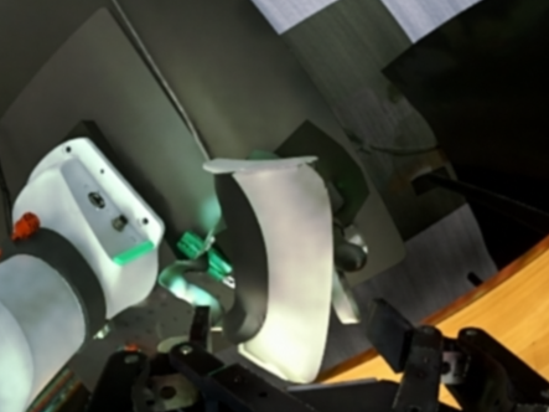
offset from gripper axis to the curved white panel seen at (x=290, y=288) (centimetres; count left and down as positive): -0.7, -0.3
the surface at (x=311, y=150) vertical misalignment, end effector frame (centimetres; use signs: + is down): -9.2
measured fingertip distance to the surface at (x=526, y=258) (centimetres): 43.1
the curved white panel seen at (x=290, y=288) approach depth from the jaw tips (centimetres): 2.8
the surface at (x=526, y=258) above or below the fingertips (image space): above
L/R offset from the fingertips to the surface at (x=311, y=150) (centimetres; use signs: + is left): -7.3
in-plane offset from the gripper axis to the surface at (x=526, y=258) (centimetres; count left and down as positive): -39.5, 2.7
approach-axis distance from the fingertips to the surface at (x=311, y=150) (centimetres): 23.3
